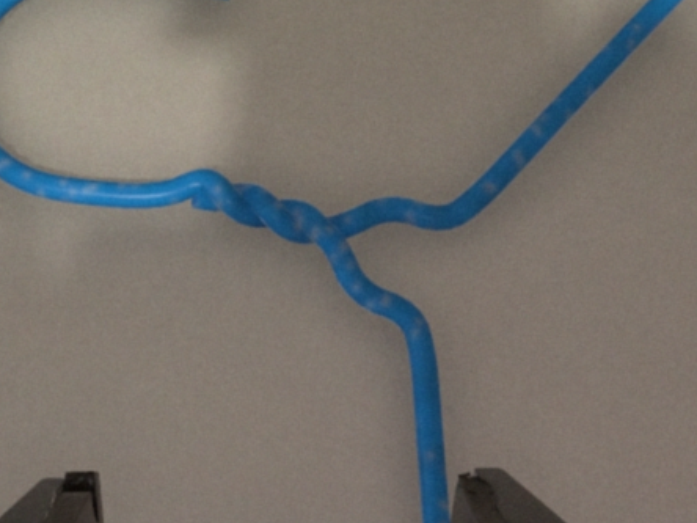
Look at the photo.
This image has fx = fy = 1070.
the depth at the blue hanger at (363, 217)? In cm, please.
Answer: Around 17.0 centimetres
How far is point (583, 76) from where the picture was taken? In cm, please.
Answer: Around 18.0 centimetres
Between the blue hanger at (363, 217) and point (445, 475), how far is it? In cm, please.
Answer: Around 4.2 centimetres
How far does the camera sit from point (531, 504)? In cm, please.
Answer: Around 8.8 centimetres
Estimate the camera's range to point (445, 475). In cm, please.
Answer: Around 15.9 centimetres
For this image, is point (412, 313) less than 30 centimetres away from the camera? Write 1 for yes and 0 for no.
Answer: 1
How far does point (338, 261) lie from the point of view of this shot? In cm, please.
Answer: Around 16.8 centimetres
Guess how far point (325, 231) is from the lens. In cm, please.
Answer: Around 16.8 centimetres
